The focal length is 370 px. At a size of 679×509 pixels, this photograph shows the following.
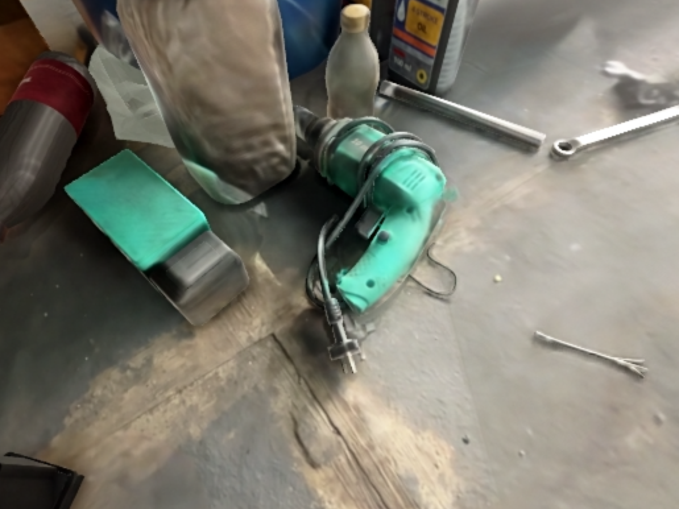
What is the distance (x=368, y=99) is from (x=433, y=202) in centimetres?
14.5

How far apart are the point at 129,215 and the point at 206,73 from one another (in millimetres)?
148

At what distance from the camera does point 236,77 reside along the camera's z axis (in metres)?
0.32

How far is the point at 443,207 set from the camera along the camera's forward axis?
15.62 inches

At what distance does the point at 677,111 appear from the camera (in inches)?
20.79

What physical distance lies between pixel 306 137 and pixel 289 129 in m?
0.05

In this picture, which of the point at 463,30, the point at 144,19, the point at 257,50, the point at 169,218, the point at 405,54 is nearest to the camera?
the point at 144,19

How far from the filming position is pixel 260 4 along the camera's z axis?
30.4 cm

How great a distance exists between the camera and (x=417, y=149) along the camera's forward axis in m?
0.40

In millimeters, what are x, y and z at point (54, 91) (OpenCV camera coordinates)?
(-353, -200, 452)

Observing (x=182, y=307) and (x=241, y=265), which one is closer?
(x=182, y=307)

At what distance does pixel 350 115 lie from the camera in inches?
17.59

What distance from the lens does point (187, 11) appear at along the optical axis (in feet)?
0.91

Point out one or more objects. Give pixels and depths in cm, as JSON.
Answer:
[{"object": "large dusty plastic jar", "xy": [222, 66], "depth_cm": 30.8}, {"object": "green grey case", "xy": [168, 256], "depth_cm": 34.2}, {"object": "wrench", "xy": [628, 128], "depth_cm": 51.0}, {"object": "small dusty bottle", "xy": [346, 59], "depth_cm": 40.0}, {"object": "grey plastic bottle", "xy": [11, 172], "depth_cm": 38.0}, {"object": "green power drill", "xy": [417, 206], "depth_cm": 38.1}]

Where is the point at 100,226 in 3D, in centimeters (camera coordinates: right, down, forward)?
(-22.4, -2.6, 33.8)

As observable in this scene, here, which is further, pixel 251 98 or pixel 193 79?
pixel 251 98

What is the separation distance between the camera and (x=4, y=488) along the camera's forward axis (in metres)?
0.22

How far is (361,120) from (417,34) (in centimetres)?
17.5
